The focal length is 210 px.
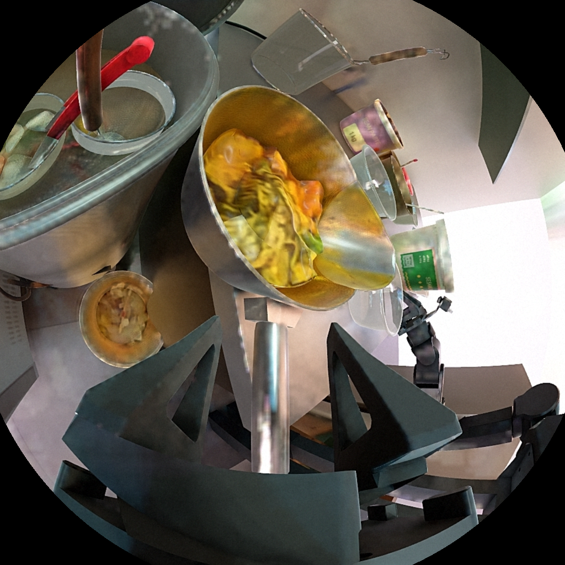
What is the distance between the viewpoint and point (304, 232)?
243 mm

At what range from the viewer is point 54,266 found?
15.8 cm

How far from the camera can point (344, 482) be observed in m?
0.027

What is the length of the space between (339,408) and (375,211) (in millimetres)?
260

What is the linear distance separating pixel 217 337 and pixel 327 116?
0.569m

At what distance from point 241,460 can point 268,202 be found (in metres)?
1.069

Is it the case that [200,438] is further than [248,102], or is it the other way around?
[248,102]

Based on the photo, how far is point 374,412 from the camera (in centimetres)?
5.1

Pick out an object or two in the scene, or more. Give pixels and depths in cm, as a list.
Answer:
- food scraps [127, 327]: 65.4 cm
- steel saucepan [355, 250]: 28.2 cm
- tall strainer [293, 72]: 24.3 cm
- round orange-brown container [125, 352]: 56.2 cm

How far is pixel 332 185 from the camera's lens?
0.836ft

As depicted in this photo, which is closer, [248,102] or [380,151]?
[248,102]

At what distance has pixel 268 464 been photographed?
10.3cm

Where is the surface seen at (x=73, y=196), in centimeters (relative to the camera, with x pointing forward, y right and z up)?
(9.1, -14.9, 6.1)

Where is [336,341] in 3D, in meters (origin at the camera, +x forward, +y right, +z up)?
(0.092, 0.025, -0.027)

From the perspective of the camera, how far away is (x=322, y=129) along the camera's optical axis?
20.5cm

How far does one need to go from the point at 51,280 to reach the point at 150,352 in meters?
0.396

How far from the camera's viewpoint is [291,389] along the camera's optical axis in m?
0.249

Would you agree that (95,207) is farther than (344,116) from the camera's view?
No
